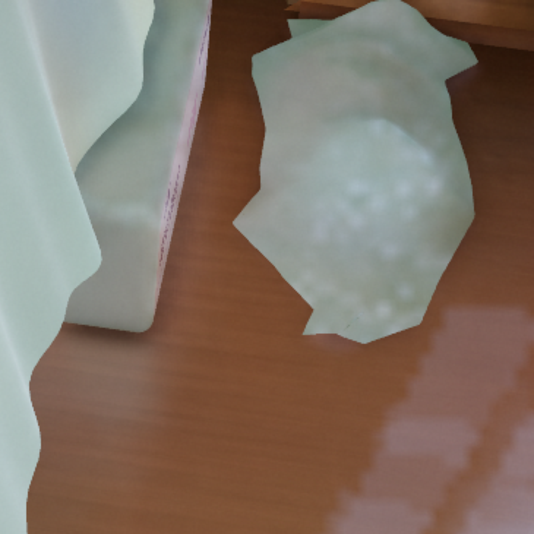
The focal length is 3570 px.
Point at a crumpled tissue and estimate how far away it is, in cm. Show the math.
Position in the image: (366, 274)
Edge pixels: (261, 158), (470, 182)
Apparent size = √((470 - 261)² + (182 - 158)²) = 210 px
True size ≈ 7.5 cm
Depth = focal length · true size / apparent size = 3570 · 7.5 / 210 = 127.5 cm
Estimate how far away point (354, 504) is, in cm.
116.1
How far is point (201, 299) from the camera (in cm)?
123.2
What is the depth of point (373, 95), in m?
1.280
